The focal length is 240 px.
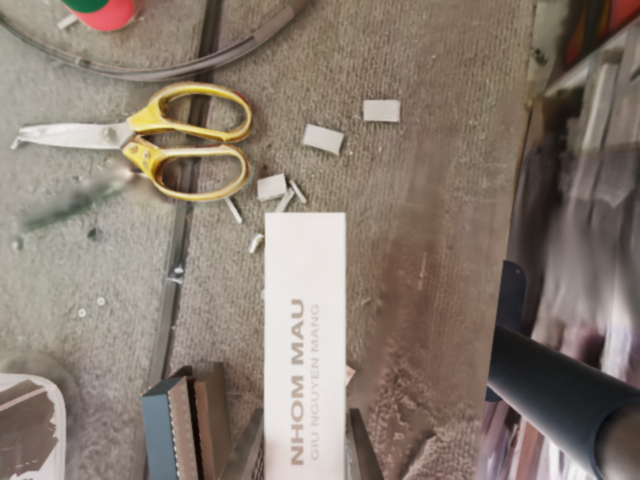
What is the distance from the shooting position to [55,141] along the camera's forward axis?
0.196 meters

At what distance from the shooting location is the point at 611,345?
2.092 ft

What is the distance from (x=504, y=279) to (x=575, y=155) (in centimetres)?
48.7

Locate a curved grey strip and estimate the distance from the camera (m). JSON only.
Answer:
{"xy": [231, 50], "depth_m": 0.188}

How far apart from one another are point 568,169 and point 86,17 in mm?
1246

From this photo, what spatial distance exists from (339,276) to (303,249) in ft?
0.060

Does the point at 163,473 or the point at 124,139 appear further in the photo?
the point at 124,139

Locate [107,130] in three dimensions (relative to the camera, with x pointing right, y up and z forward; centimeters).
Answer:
(-17.2, 8.9, 19.2)

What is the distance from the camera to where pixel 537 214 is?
0.948 metres

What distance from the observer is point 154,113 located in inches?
7.31

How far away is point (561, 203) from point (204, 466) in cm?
118.5

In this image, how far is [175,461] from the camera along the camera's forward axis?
0.144 m

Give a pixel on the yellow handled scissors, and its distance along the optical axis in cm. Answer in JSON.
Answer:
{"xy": [52, 133], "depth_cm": 19.6}

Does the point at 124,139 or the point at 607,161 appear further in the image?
the point at 607,161

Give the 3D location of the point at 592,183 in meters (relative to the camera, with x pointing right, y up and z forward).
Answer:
(0.867, 0.180, 0.755)

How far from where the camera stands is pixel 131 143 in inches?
7.42

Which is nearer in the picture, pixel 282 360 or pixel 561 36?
pixel 282 360

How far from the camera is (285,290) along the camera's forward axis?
0.096 metres

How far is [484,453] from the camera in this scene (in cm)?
100.1

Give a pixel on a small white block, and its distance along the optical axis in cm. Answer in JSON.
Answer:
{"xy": [322, 140], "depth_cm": 19.0}

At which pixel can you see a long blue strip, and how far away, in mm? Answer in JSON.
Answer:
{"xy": [177, 426], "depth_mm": 149}

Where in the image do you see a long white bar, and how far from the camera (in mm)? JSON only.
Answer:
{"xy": [303, 440], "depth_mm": 95}
